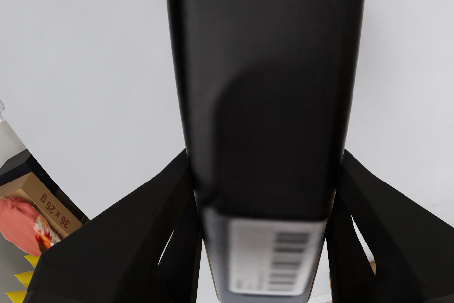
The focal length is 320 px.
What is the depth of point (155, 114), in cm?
20.0
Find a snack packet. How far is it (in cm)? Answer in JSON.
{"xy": [15, 211], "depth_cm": 101.9}
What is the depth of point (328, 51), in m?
0.067
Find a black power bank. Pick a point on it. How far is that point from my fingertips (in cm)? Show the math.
Where the fingertips would meet: pixel (264, 148), depth ≈ 11.9 cm
Black power bank: pixel (265, 125), depth ≈ 7.7 cm
Ahead = object depth - fingertip depth = 7.7 - 11.9 = -4.2 cm
Right of the fingertips ≈ 0.0 cm
Down from the fingertips ≈ -1.1 cm
Distance = √(ahead² + right² + down²) = √((-4.2)² + 0.0² + (-1.1)²) = 4.3 cm
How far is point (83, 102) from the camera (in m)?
0.196
